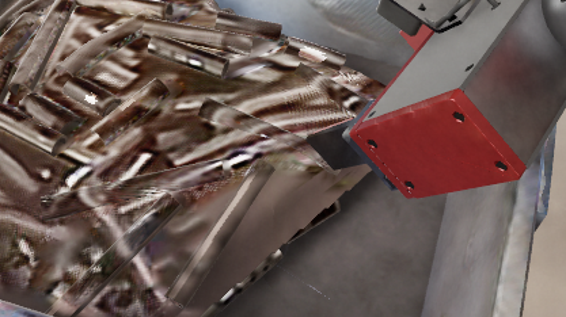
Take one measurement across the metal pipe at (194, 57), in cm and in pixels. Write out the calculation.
Real size ≈ 5.7 cm
Endpoints: (149, 42), (228, 69)
Size in the image = sqrt((228 - 149)^2 + (69 - 42)^2) = 83 px
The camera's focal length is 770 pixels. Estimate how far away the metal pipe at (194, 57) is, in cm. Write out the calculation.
Distance = focal length * real size / size in the image = 770 * 5.7 / 83 = 52.9 cm
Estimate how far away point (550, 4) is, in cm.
31.5
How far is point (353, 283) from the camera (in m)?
0.533
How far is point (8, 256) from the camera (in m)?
0.477
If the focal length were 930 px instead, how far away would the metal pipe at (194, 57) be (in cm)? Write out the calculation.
Distance = focal length * real size / size in the image = 930 * 5.7 / 83 = 63.9 cm
